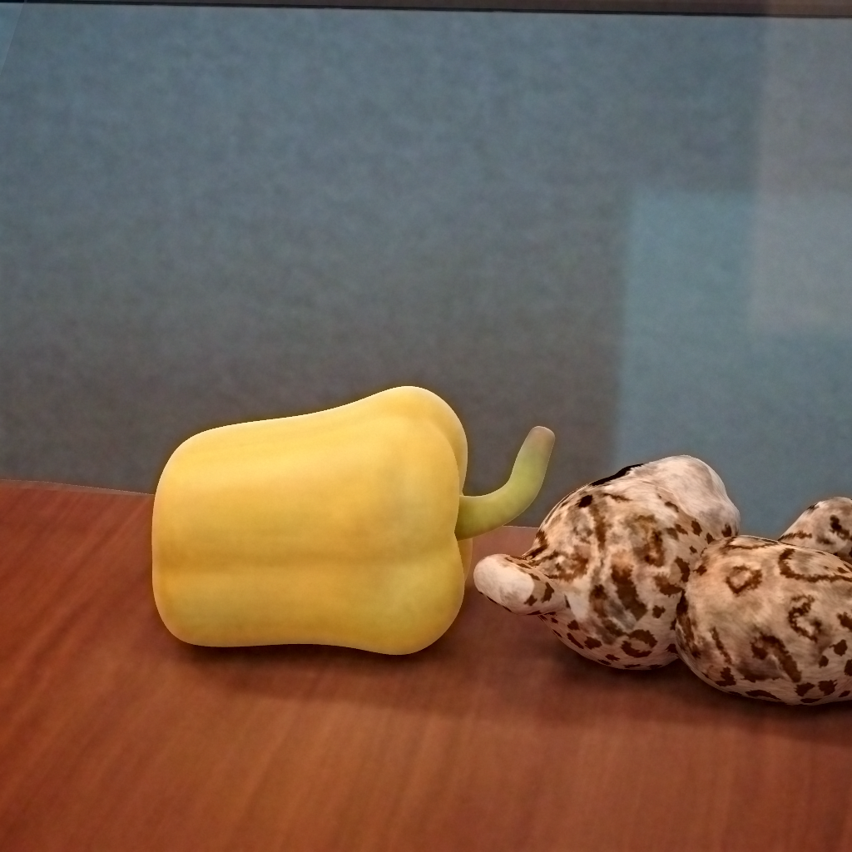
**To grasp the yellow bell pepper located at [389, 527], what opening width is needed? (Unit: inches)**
Around 1.7 inches.

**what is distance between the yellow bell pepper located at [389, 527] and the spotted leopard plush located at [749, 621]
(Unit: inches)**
Around 2.5 inches.

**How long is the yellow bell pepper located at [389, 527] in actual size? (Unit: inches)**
Around 2.5 inches.

